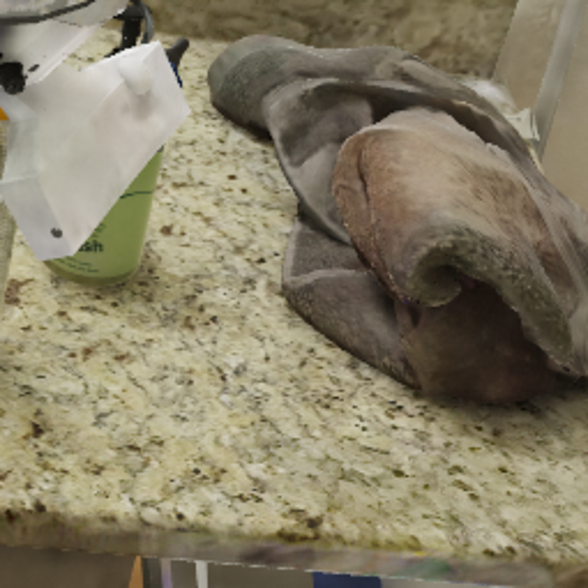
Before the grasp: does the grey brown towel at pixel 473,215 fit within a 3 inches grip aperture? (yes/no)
no
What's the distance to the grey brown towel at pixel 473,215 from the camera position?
40.7 inches
